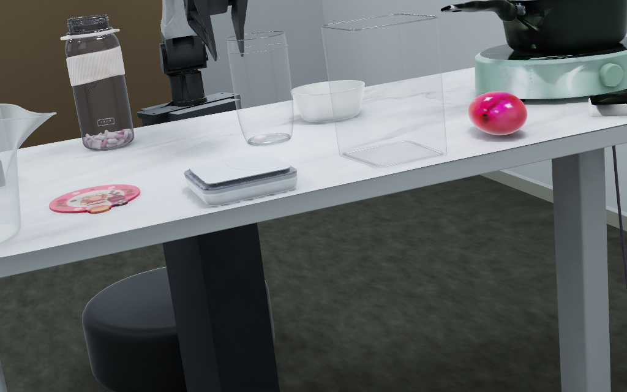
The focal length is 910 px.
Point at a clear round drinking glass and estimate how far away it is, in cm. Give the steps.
Location: (265, 118)
Edges: (255, 32), (272, 144)
Size in the image = sqrt((272 - 255)^2 + (144 - 32)^2) = 113 px
Actual size ≈ 17.2 cm
Distance from the camera = focal length * actual size / size in the image = 910 * 17.2 / 113 = 138.5 cm
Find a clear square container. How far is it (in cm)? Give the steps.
Location: (391, 117)
Edges: (331, 99), (441, 83)
Size in the image = sqrt((441 - 331)^2 + (99 - 83)^2) = 111 px
Actual size ≈ 14.5 cm
Distance from the camera = focal length * actual size / size in the image = 910 * 14.5 / 111 = 118.9 cm
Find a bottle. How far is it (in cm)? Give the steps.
Location: (101, 49)
Edges: (87, 15), (106, 149)
Size in the image = sqrt((106 - 87)^2 + (149 - 15)^2) = 135 px
Actual size ≈ 20.2 cm
Distance from the camera = focal length * actual size / size in the image = 910 * 20.2 / 135 = 136.2 cm
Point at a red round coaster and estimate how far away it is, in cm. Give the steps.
Location: (95, 201)
Edges: (49, 207), (140, 192)
Size in the image = sqrt((140 - 49)^2 + (207 - 192)^2) = 92 px
Actual size ≈ 10.9 cm
Distance from the camera = focal length * actual size / size in the image = 910 * 10.9 / 92 = 107.8 cm
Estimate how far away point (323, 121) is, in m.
1.43
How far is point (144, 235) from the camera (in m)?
1.00
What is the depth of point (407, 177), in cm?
110.3
